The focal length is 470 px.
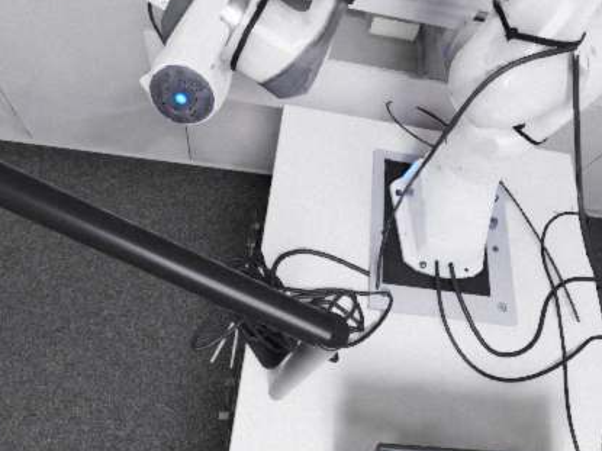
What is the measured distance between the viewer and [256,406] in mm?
666

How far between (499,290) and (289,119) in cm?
47.9

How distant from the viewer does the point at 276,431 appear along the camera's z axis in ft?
2.150

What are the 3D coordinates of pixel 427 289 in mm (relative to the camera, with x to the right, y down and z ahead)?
(212, 102, 748)

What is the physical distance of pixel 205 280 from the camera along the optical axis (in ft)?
0.979

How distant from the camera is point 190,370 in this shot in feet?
4.564

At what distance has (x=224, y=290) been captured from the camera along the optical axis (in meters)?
0.300

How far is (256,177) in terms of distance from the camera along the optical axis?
1.670 m

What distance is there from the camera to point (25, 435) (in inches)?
50.69

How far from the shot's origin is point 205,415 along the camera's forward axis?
134.8cm

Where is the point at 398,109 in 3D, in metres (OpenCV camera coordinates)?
(0.206, -0.236, 0.927)

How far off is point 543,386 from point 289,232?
47.1 cm

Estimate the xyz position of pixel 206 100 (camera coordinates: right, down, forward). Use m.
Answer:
(-0.096, -0.138, 0.525)

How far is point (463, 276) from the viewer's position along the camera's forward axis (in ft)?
2.478
